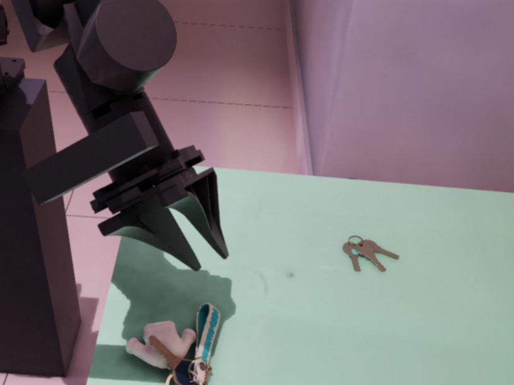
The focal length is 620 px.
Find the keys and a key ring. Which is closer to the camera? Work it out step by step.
Keys: at (366, 245), depth ≈ 66.6 cm
Key ring: at (166, 339), depth ≈ 52.5 cm
Depths: 52.5 < 66.6
Closer to the camera: key ring
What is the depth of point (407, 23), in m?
1.160
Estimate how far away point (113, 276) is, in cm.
61.4
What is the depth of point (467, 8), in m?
1.135
